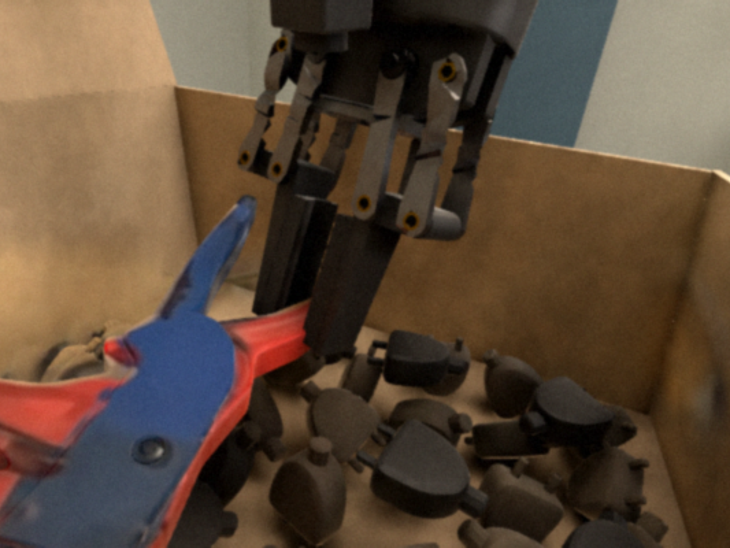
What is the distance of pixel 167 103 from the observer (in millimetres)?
315

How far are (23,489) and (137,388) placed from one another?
38 millimetres

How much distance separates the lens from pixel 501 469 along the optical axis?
0.198 meters

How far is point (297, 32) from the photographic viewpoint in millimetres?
149

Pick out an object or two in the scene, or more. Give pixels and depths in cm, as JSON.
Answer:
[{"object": "black plug", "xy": [434, 476], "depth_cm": 16.5}]

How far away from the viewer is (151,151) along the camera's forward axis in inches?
11.97

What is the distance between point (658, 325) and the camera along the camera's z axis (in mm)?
263

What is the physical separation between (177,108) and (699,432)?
34.4 cm

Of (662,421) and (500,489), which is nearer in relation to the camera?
(500,489)

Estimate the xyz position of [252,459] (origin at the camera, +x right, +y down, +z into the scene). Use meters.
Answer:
(-0.045, 0.074, 0.190)

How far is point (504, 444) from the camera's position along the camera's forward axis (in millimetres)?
223

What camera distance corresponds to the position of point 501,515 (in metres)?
0.191

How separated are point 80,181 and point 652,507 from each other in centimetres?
32.6

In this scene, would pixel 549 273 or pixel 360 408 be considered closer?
pixel 360 408

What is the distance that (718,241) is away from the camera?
8.56 inches

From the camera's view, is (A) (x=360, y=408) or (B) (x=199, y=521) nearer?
(B) (x=199, y=521)

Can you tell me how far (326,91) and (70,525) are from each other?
0.515ft

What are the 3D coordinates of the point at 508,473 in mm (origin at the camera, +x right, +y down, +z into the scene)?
(57, 79, 196)
